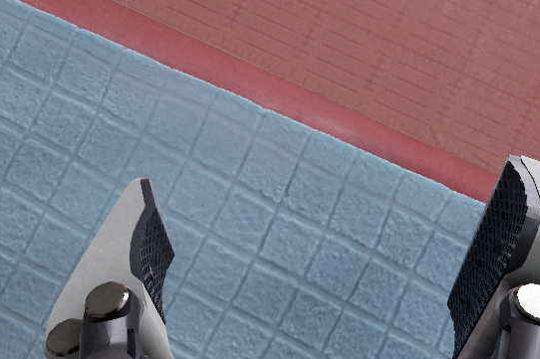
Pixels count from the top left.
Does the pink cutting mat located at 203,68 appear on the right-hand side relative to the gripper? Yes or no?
No
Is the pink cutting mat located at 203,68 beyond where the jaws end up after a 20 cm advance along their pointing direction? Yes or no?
No
